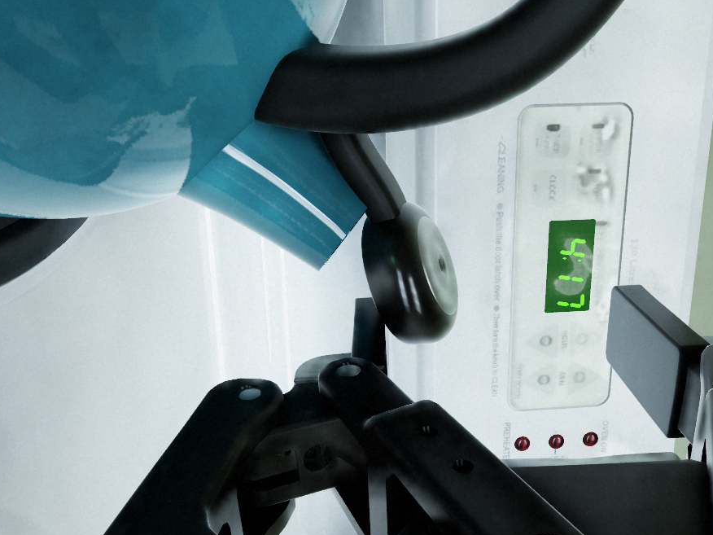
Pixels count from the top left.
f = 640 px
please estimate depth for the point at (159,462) Roughly 98 millimetres from the viewpoint.
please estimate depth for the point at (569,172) Roughly 287 millimetres from the viewpoint.
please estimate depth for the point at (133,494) Roughly 91 millimetres from the viewpoint.
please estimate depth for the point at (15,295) Roughly 216 millimetres from the viewpoint.
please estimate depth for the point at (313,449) Roughly 120 millimetres from the viewpoint.
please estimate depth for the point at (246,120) Roughly 144 millimetres from the viewpoint.
